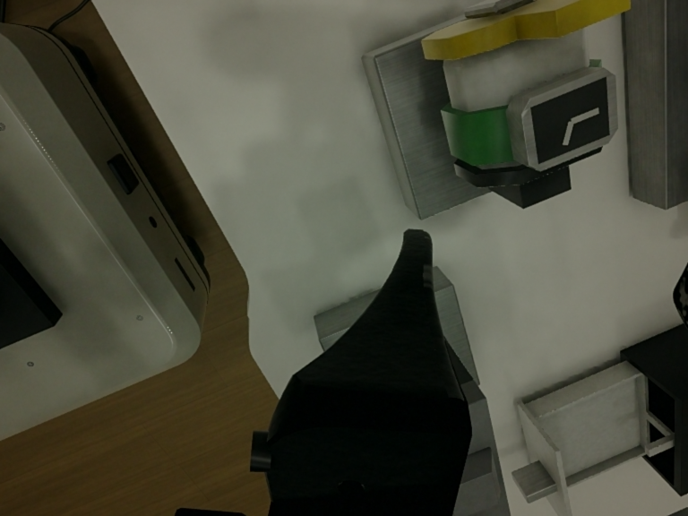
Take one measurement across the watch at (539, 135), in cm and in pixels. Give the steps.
Real size ≈ 2.7 cm
Opposite edges: (525, 90), (549, 167)
Size in the image = sqrt((549 - 525)^2 + (167 - 90)^2) = 81 px
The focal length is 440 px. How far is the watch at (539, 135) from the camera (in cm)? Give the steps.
Depth = focal length * real size / size in the image = 440 * 2.7 / 81 = 14.7 cm
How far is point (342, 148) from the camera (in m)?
0.234
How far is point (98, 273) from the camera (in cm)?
56.9
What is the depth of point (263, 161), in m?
0.229
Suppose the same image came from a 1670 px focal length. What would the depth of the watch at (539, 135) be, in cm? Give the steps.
Depth = focal length * real size / size in the image = 1670 * 2.7 / 81 = 55.7 cm
